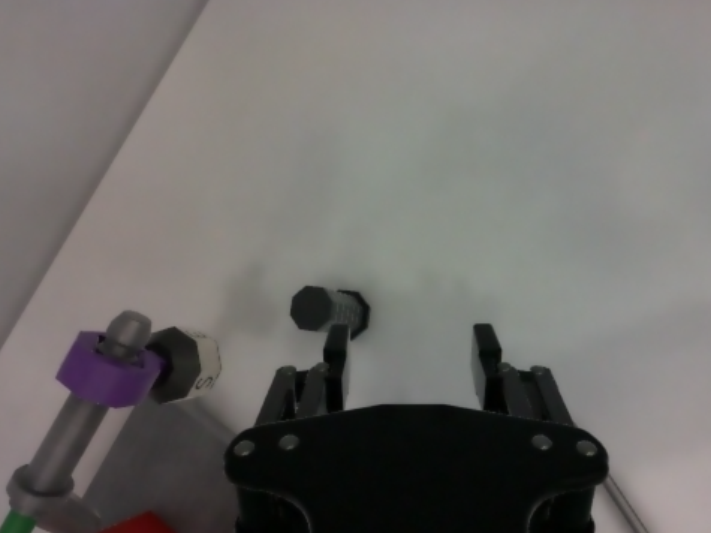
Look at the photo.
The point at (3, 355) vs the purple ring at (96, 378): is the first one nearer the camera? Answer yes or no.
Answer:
No
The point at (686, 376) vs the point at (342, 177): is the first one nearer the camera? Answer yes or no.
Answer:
Yes
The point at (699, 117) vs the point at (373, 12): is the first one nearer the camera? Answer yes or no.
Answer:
Yes
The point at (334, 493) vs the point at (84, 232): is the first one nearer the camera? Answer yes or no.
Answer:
Yes
